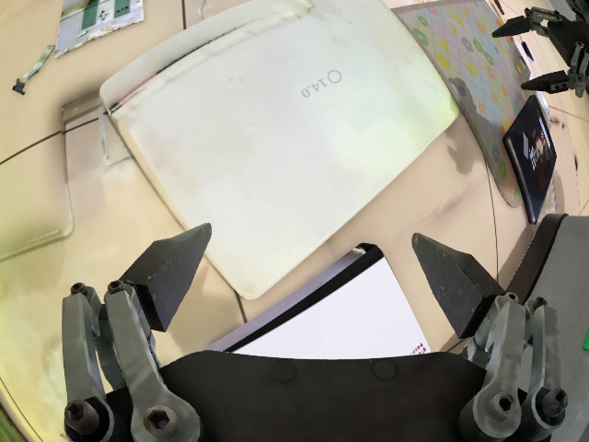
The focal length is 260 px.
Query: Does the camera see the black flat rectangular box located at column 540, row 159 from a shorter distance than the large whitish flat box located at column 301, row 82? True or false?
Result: false
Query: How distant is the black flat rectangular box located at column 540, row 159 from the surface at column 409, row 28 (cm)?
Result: 41.5 cm
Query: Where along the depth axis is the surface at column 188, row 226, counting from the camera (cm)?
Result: 19.8 cm
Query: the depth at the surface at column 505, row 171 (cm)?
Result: 34.0 cm
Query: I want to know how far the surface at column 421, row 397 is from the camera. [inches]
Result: 1.4 in
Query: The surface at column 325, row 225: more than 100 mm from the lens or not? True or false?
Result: true
